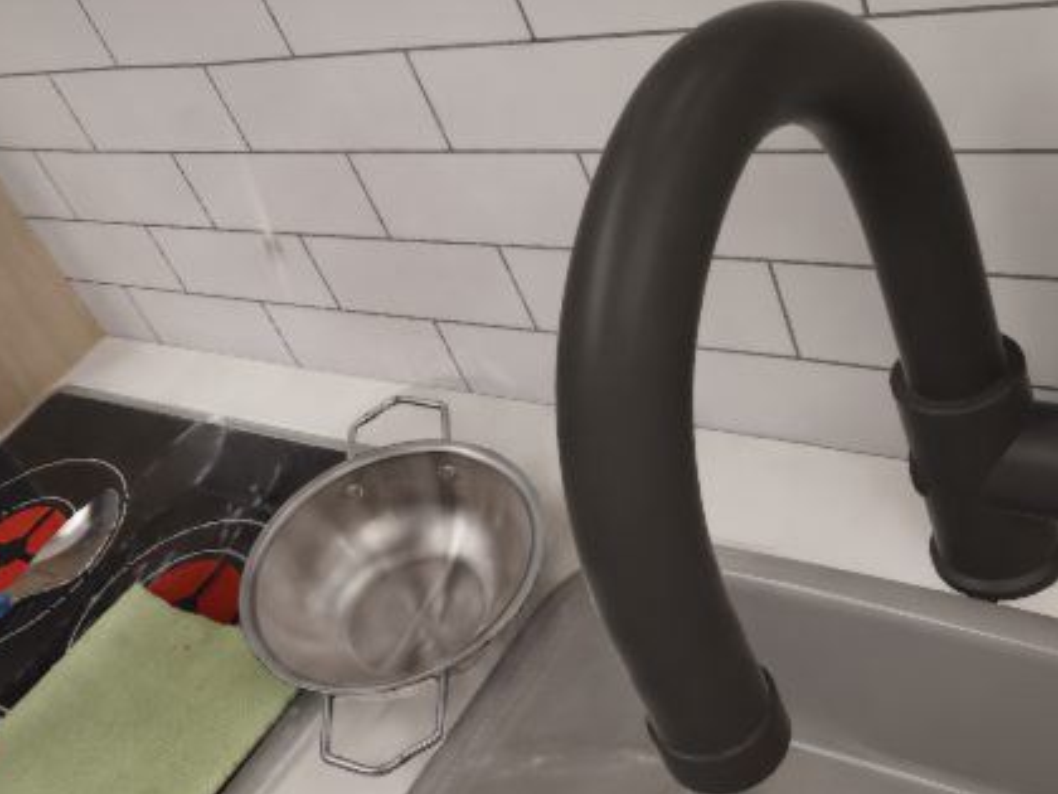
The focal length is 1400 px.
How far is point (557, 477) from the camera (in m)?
0.476
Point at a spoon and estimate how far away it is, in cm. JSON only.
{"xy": [66, 543], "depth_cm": 49.2}
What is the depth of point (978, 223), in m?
0.343
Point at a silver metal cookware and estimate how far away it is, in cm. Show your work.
Location: (404, 545)
Endpoints: (304, 690), (504, 456)
Size in the image = √((504 - 304)² + (690 - 456)²) = 308 px
Physical size ≈ 9.7 cm
Distance from the camera = focal length × physical size / size in the image = 1400 × 9.7 / 308 = 44.1 cm
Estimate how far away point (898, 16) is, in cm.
31.6
